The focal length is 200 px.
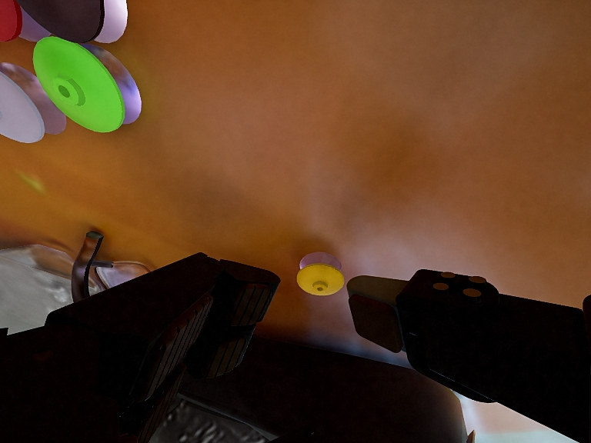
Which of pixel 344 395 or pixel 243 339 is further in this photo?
pixel 344 395

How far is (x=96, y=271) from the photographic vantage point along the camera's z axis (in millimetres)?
132

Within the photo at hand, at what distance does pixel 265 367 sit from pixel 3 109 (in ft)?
0.613

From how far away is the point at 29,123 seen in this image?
0.227 ft

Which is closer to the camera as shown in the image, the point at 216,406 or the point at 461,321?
the point at 461,321

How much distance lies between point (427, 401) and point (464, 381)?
153 millimetres

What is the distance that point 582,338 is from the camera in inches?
1.66

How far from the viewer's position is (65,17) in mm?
51

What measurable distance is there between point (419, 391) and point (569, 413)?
162mm

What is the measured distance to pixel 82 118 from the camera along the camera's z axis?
6.6cm

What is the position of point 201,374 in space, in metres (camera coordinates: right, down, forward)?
(-0.038, 0.061, 0.080)

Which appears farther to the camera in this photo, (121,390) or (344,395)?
(344,395)

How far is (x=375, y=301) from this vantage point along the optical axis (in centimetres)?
7.3

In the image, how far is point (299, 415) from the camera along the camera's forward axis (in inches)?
5.12

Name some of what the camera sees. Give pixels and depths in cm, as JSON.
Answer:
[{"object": "yellow plastic disc", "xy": [317, 268], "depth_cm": 9.8}, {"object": "green plastic disc", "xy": [113, 100], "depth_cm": 6.2}]

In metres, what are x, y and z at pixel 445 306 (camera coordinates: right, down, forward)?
(0.041, 0.023, 0.056)

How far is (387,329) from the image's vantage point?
70 mm

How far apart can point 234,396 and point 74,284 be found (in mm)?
121
